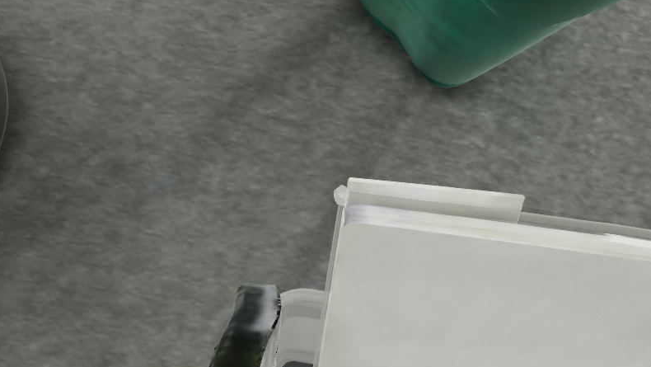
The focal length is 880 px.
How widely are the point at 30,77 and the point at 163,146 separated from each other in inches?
1.97

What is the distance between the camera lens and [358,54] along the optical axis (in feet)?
0.976

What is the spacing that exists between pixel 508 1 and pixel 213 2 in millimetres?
121

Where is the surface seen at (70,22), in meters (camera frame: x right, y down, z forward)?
(-0.084, -0.053, 0.288)

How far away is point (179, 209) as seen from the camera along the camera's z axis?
0.915 feet

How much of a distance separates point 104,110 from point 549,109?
0.150 m

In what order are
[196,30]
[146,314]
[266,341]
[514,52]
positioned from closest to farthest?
[266,341] → [514,52] → [146,314] → [196,30]

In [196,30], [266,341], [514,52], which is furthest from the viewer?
[196,30]

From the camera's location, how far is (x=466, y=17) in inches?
8.97

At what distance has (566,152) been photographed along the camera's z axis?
302 millimetres

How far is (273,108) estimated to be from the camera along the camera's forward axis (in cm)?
28.9

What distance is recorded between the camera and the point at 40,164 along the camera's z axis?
27.8 cm

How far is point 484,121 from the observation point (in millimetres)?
300

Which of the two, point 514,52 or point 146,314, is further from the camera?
point 146,314

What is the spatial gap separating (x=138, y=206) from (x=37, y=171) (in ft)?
0.113

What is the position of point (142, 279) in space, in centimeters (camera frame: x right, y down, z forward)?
(-5.7, 3.0, 27.3)

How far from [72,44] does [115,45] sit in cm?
1.4

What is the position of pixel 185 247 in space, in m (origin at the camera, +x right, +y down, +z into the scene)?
(-0.044, 0.020, 0.277)

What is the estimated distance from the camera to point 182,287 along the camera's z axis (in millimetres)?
275

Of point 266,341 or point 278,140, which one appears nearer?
point 266,341

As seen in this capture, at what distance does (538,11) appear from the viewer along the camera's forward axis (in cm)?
20.9

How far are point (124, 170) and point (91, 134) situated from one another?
18mm

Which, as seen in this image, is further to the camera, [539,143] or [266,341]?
[539,143]
